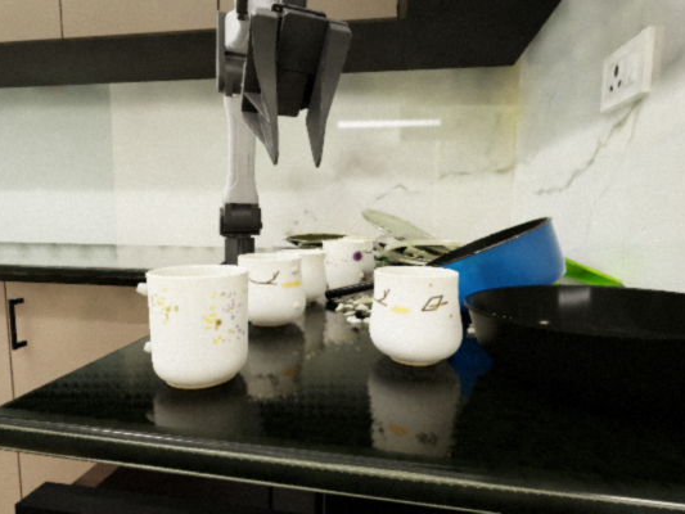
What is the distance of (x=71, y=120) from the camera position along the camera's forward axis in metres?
1.45

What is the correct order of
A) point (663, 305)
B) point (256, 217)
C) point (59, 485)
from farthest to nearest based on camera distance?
point (256, 217) > point (663, 305) > point (59, 485)

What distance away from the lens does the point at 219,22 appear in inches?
25.25

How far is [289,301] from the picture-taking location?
1.240 ft

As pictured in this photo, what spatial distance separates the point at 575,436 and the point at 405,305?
0.12m

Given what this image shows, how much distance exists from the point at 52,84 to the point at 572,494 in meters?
1.88

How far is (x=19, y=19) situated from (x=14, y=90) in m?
0.55

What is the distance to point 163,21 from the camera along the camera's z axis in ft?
3.29

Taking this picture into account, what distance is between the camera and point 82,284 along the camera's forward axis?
2.899ft

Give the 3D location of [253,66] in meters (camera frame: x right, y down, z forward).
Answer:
(-0.081, -0.175, 0.355)

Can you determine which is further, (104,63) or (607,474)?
(104,63)

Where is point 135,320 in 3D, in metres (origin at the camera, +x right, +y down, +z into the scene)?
(-0.467, 0.144, 0.873)

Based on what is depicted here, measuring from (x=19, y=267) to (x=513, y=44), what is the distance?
133.9cm

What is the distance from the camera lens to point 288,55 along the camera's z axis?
360 mm

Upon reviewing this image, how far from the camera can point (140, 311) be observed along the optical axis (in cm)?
86.9

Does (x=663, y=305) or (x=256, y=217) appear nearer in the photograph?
(x=663, y=305)

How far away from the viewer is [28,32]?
1061mm
